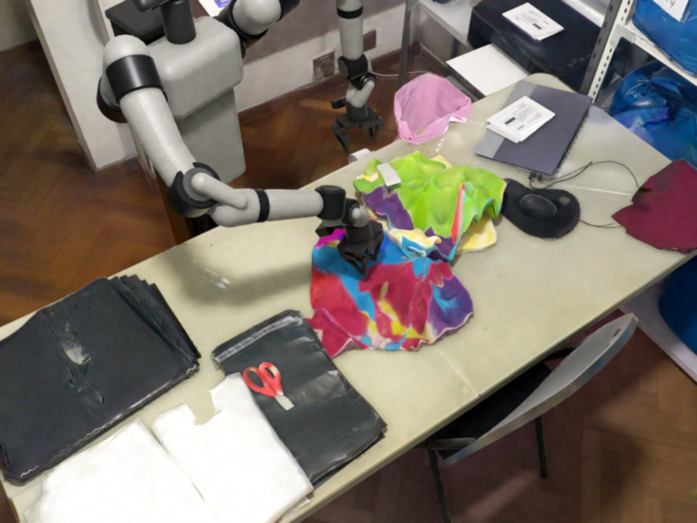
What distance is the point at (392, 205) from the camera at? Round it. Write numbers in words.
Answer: One hundred seventy-three centimetres
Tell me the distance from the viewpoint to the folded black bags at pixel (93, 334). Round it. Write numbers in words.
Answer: One hundred fifty-three centimetres
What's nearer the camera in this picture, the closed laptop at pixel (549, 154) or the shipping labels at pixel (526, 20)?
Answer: The closed laptop
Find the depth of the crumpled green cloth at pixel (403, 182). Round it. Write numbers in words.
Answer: One hundred seventy-eight centimetres
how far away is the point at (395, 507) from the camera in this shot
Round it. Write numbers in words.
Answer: Two hundred six centimetres
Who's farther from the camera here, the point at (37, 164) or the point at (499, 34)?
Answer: The point at (37, 164)
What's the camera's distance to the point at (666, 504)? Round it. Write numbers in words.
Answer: Two hundred seven centimetres
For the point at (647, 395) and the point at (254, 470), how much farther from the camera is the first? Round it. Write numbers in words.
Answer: Ninety-one centimetres
